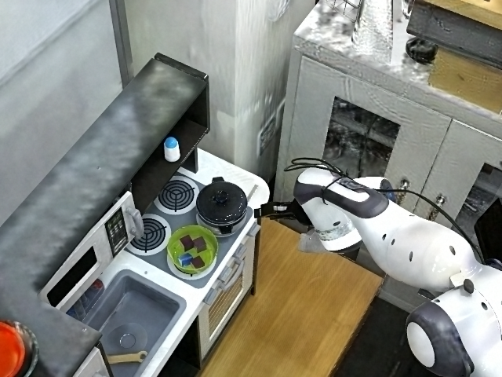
The pot lid seen at (230, 207): how wide?

Approx. 0.12 meters

Which one is more distant from the lens: the microwave door seen at (60, 292) or the green bowl seen at (172, 249)?

The green bowl

How far into the scene is the paper roll, counting from the camera?

Approx. 1.75 meters

Could you tell me how far apart the green bowl seen at (172, 249) and the paper roll seen at (373, 15) really are?

Approx. 0.74 meters

